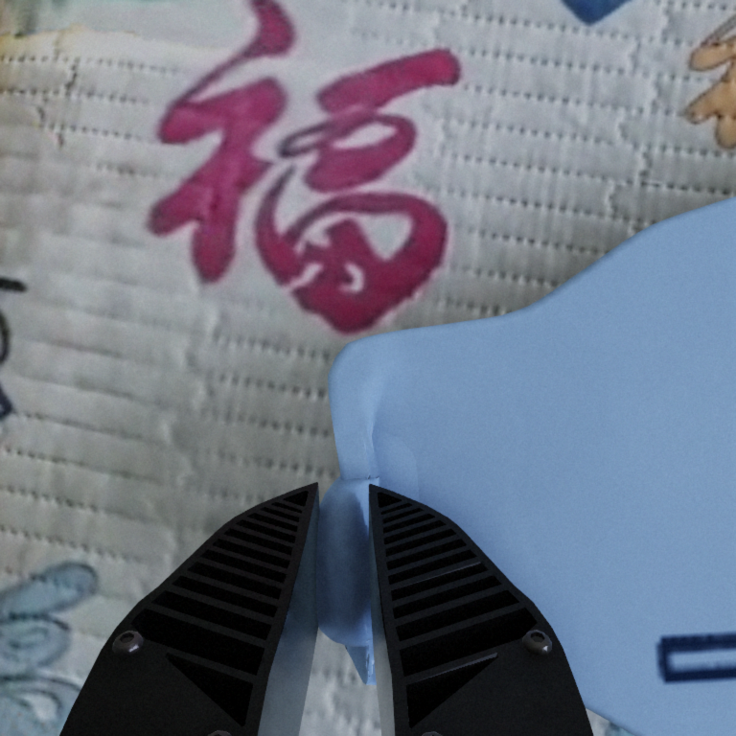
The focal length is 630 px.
Query: For point <343, 405> and point <291, 651>, which is farther from the camera?
Result: That's point <343, 405>.
Query: Depth reading at point <425, 597>?
Result: Around 0.093m.
Query: Let me know the depth of point <724, 421>.
Result: Estimated at 0.141m.
Query: For this image, determine the depth of point <317, 528>.
Result: About 0.121m from the camera.
Query: Please determine whether point <161, 638> is closer to the camera than point <651, 402>. Reply YES or NO.
Result: YES
